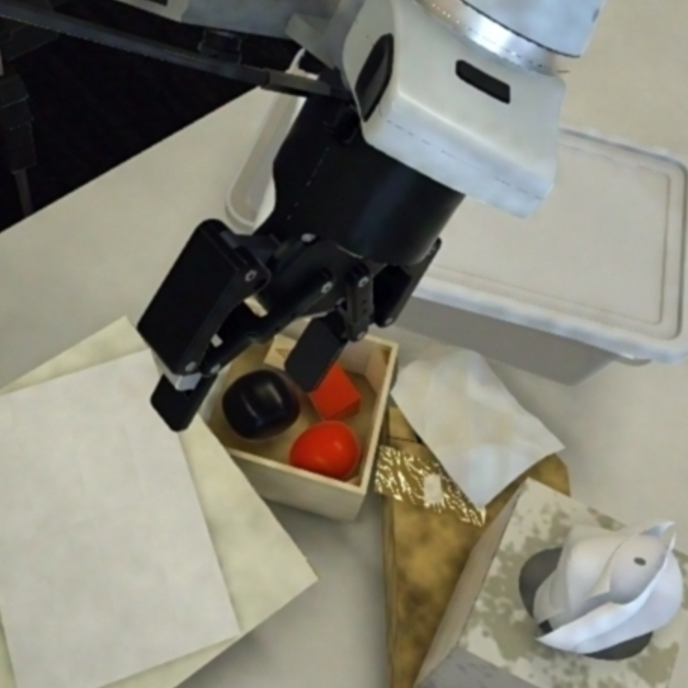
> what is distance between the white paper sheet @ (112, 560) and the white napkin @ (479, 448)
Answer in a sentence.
The white paper sheet @ (112, 560) and the white napkin @ (479, 448) are 26.3 cm apart.
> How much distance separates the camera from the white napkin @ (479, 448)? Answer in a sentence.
The z-distance from the camera to the white napkin @ (479, 448) is 69.6 cm.
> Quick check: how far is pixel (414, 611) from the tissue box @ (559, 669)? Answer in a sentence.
The tissue box @ (559, 669) lies at a distance from pixel (414, 611) of about 15.5 cm.
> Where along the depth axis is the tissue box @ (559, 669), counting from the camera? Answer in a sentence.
From the lens, the tissue box @ (559, 669) is about 50.8 cm away.
